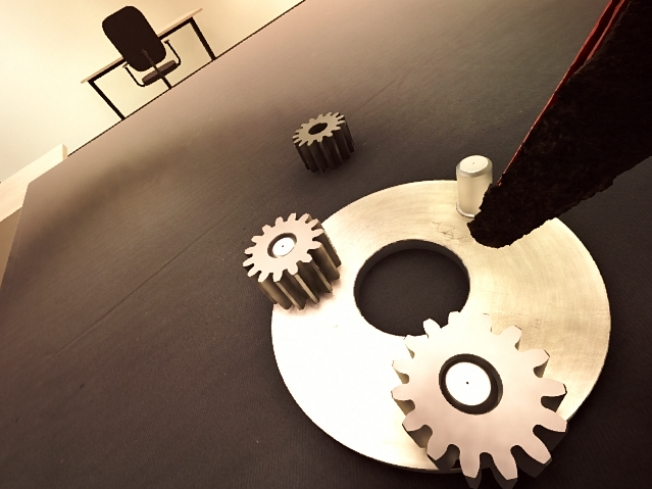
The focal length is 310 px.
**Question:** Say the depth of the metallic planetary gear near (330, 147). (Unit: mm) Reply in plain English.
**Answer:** It's 227 millimeters away.

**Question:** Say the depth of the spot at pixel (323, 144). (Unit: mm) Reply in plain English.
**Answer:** It's 220 millimeters away.

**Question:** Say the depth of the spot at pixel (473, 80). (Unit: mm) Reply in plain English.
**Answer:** It's 242 millimeters away.

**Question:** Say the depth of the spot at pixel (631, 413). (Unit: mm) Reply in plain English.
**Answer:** It's 92 millimeters away.

